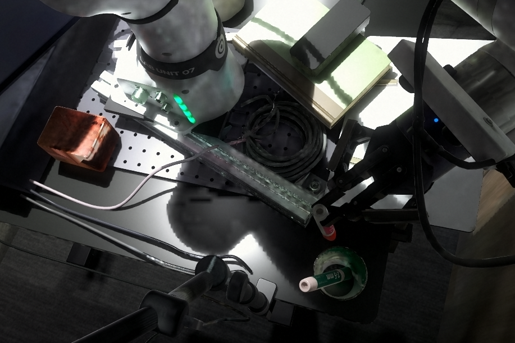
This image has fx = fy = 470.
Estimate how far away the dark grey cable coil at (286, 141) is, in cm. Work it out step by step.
Actual size ≈ 15.8 cm
Edges: (242, 103), (314, 165)
Size in pixels = √((314 − 242)² + (165 − 103)²) = 95 px
Depth = focal length × actual size / size in pixels = 470 × 15.8 / 95 = 78.2 cm
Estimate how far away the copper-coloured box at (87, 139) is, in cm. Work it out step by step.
Actual size ≈ 11.1 cm
Edges: (44, 128), (114, 147)
Size in pixels = √((114 − 44)² + (147 − 128)²) = 73 px
Depth = focal length × actual size / size in pixels = 470 × 11.1 / 73 = 71.5 cm
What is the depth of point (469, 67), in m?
0.44
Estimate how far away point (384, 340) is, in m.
1.43
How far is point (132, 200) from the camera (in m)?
0.76
